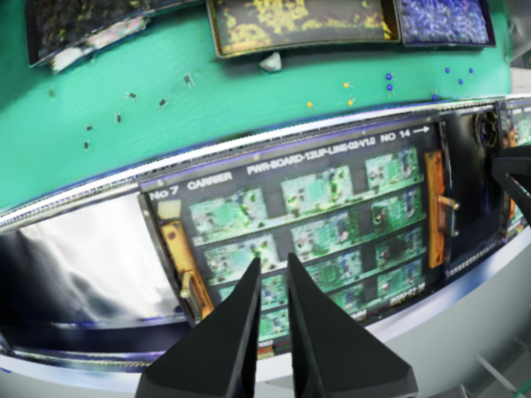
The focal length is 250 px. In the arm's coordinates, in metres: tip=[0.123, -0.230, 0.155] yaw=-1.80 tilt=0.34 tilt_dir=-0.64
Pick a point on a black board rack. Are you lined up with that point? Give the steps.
Black board rack: pixel (396, 134)
Spot straight below the gripper: (256, 205)
Offset right in the picture ≈ 0.143 m
Offset up in the picture ≈ 0.067 m
Picture right, in the arm's axes = (cos(yaw), sin(yaw)) = (cos(-1.80), sin(-1.80)) = (-0.227, -0.974)
Picture up, in the arm's axes = (-sin(yaw), cos(yaw)) = (0.974, -0.227)
Move = offset right × picture right + offset up × picture up = 0.143 × (-0.227, -0.974) + 0.067 × (0.974, -0.227) = (0.033, -0.154) m
New position = tip + move = (0.123, -0.230) + (0.033, -0.154) = (0.156, -0.384) m
Length of the move = √(0.033² + (-0.154)²) = 0.157 m
Lined up (within 0.02 m)? 0.157 ≥ 0.02, so no
